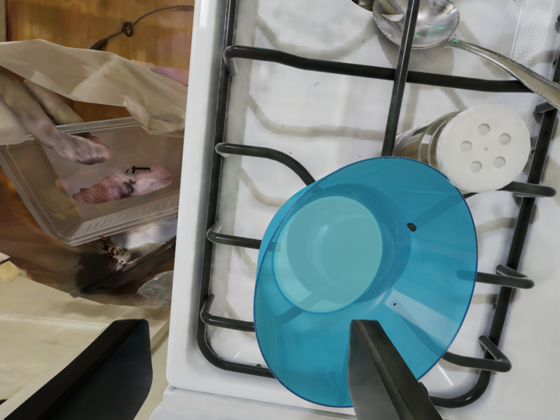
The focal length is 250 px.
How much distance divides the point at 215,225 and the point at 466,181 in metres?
0.151

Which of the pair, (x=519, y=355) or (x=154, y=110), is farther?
(x=154, y=110)

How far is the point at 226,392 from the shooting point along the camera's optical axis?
0.206 m

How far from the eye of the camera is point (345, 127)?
0.663 feet

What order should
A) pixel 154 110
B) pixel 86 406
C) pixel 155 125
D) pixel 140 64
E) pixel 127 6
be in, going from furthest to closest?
pixel 127 6, pixel 140 64, pixel 154 110, pixel 155 125, pixel 86 406

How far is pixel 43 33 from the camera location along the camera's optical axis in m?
1.093

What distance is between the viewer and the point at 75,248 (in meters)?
0.372

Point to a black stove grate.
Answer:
(388, 144)

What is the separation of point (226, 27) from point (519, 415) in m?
0.360

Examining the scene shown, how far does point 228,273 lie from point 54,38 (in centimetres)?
150.2

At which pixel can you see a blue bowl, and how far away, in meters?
(368, 251), 0.167 meters

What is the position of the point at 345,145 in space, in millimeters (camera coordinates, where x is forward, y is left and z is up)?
(204, -53, 51)

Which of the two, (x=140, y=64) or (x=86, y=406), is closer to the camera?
(x=86, y=406)

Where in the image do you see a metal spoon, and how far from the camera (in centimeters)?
[550, 95], 13.8 centimeters

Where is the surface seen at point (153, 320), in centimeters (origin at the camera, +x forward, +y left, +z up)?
(44.1, 21.9, -19.3)

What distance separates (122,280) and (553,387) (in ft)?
1.462

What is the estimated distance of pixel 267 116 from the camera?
20.4 cm

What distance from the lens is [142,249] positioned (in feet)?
1.168

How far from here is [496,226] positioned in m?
0.192

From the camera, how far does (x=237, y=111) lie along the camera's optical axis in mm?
197
